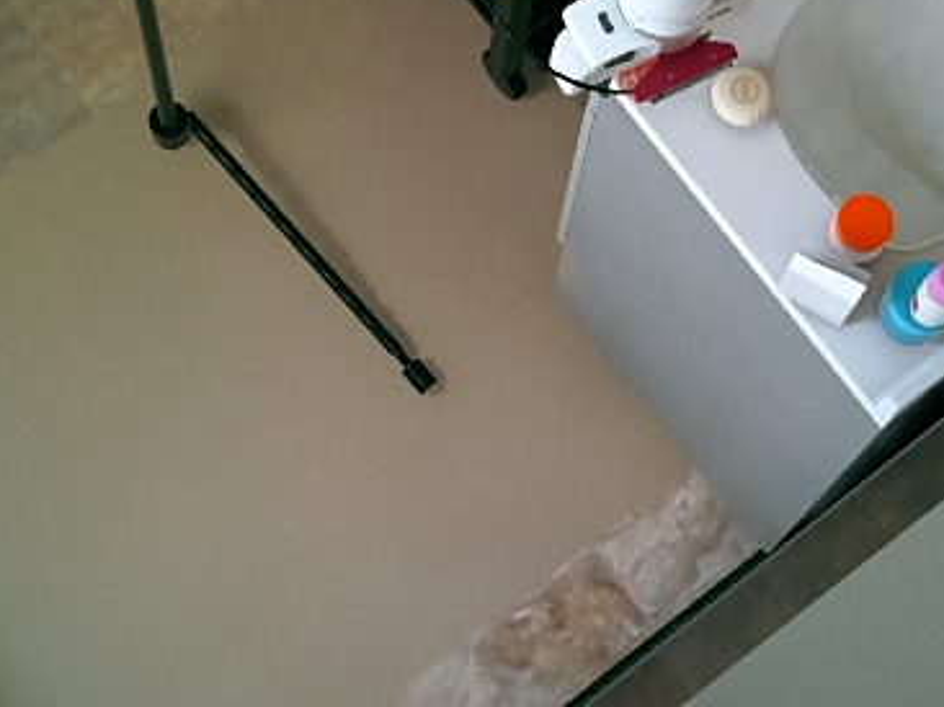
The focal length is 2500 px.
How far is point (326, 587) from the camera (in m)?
3.190
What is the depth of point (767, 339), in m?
2.593
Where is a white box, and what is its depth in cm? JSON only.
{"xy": [816, 277], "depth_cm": 234.0}
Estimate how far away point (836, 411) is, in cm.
253.9
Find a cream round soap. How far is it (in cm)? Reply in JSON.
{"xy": [731, 91], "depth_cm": 245.8}
